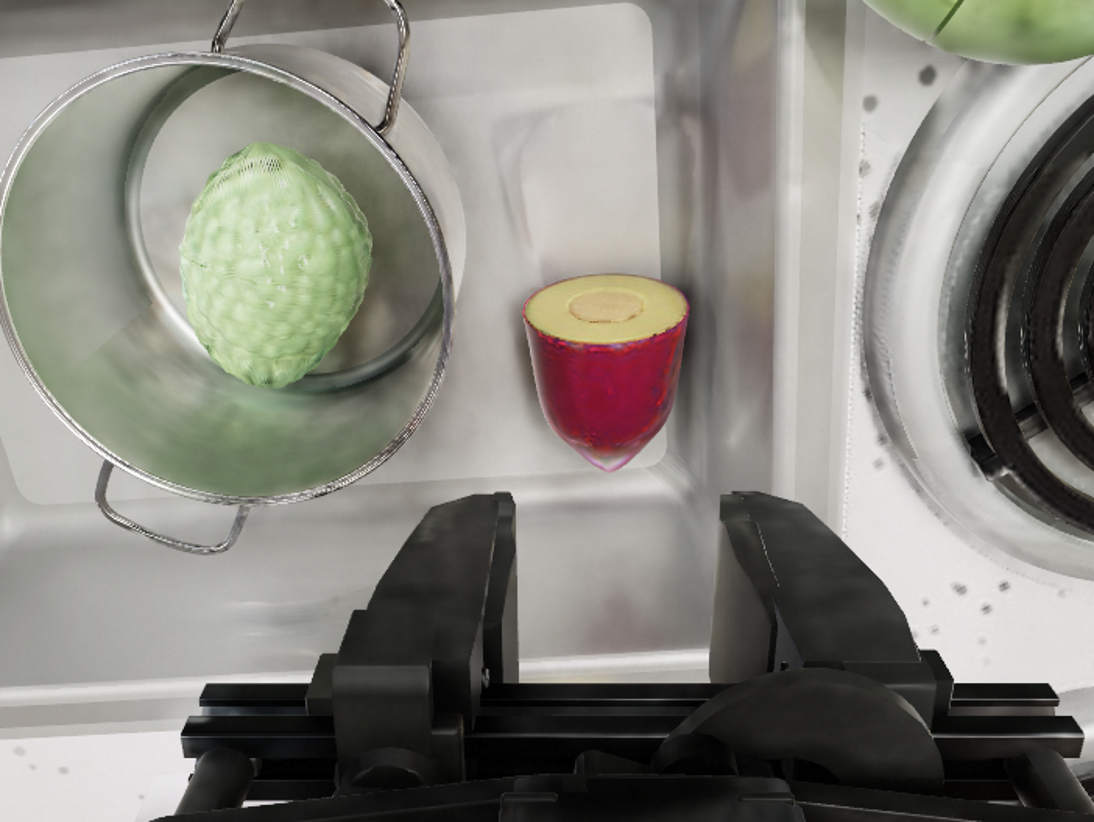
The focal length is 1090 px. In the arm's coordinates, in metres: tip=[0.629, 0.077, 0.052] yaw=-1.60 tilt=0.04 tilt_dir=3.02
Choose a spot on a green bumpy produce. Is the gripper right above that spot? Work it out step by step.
Green bumpy produce: at (290, 226)
Going straight down, the gripper lands at: (594, 354)
Offset right in the image ≈ -0.066 m
Offset up in the image ≈ 0.030 m
Image right, in the arm's axes = (cos(yaw), sin(yaw)) = (cos(-1.60), sin(-1.60)) = (-0.029, -1.000)
Image up, in the arm's axes = (-sin(yaw), cos(yaw)) = (1.000, -0.029)
Move = offset right × image right + offset up × image up = -0.066 × (-0.029, -1.000) + 0.030 × (1.000, -0.029) = (0.032, 0.065) m
New position = tip + move = (0.629, 0.077) + (0.032, 0.065) = (0.661, 0.142) m
Distance to move = √(0.032² + 0.065²) = 0.072 m
Lined up (within 0.02 m)? 0.072 ≥ 0.02, so no
